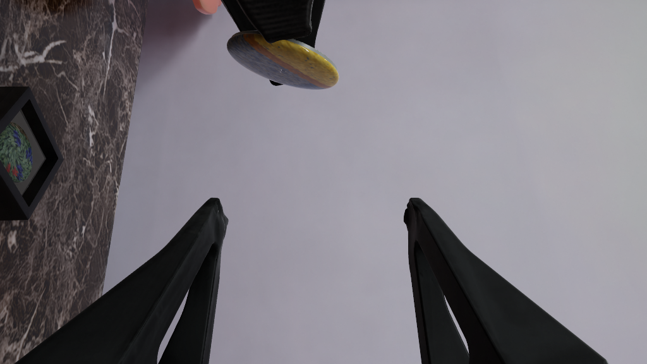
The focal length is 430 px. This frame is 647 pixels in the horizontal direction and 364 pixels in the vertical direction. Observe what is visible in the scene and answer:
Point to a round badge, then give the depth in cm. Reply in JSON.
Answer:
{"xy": [294, 54], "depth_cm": 14.7}

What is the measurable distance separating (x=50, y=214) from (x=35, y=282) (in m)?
0.06

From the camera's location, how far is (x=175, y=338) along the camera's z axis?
12.6 cm

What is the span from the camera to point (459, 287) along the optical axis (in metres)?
0.10

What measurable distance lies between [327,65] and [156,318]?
3.93 inches

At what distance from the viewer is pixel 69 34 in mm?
416

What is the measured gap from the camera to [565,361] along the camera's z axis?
76 mm

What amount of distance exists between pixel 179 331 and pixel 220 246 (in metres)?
0.03

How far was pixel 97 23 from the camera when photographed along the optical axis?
0.48 meters

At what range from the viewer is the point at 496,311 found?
88 millimetres

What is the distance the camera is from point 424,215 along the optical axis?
0.416ft

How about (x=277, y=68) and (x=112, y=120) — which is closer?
(x=277, y=68)

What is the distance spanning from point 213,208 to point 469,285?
7.7cm

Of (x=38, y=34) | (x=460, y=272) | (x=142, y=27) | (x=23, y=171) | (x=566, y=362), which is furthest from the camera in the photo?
(x=142, y=27)

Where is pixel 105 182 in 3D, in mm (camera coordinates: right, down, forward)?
(-246, 1, 488)

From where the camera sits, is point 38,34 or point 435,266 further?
point 38,34

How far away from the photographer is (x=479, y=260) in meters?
0.11

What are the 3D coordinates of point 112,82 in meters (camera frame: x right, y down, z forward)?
(-0.251, -0.118, 0.514)
